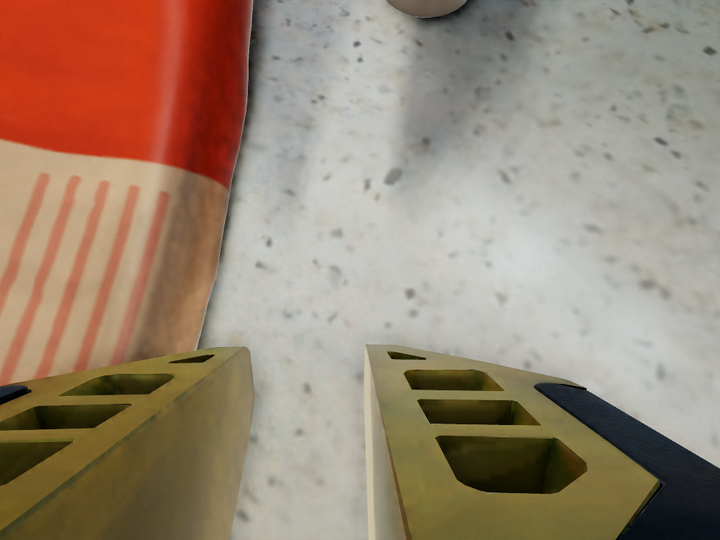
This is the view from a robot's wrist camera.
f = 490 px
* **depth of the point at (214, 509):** 7 centimetres
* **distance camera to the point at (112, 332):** 9 centimetres
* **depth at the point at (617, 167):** 12 centimetres
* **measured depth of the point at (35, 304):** 9 centimetres
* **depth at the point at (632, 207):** 11 centimetres
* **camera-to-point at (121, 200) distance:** 10 centimetres
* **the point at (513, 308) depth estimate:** 11 centimetres
